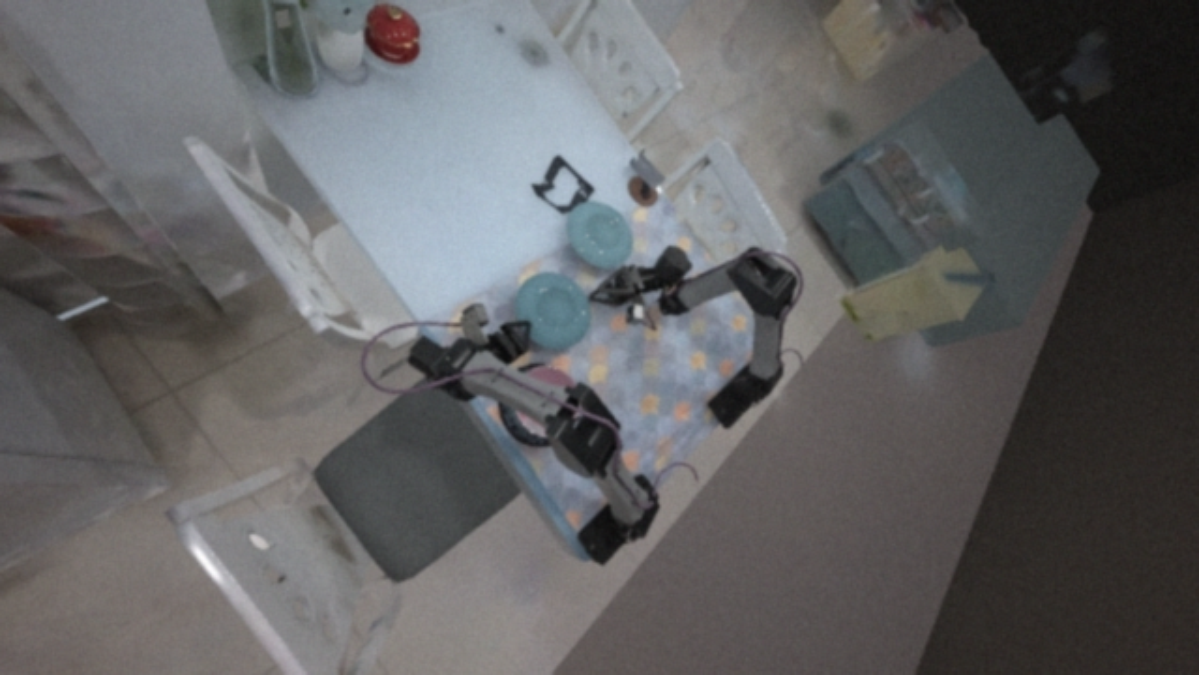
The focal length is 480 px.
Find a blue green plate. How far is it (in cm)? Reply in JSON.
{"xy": [600, 240], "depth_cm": 114.8}
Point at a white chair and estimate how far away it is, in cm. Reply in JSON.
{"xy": [407, 492], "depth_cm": 116.2}
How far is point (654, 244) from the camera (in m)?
1.309
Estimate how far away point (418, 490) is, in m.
1.174
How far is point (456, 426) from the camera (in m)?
1.253
